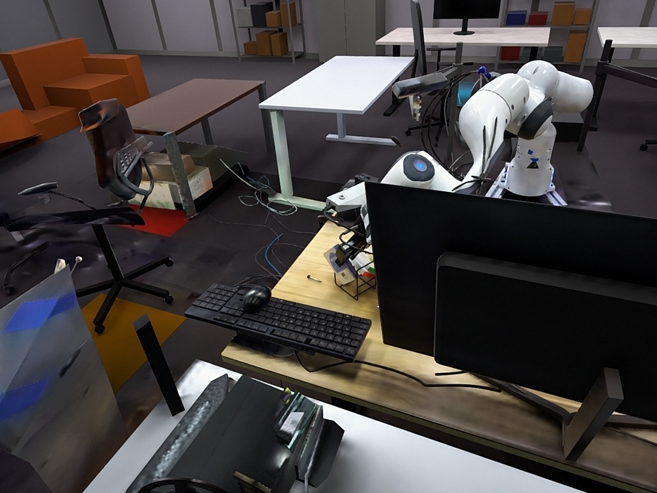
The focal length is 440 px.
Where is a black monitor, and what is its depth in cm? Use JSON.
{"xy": [435, 264], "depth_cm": 70.2}
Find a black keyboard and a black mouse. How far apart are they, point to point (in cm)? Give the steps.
Black keyboard: pixel (341, 338), depth: about 95.6 cm
Black mouse: pixel (252, 305), depth: about 103.3 cm
Difference across the image: about 21.3 cm
Depth difference = 103.3 - 95.6 = 7.7 cm
Distance = sqrt(difference across the image^2 + depth difference^2) = sqrt(21.3^2 + 7.7^2) = 22.6 cm
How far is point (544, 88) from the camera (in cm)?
114.7
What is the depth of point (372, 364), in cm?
95.3
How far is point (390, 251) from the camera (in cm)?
72.1
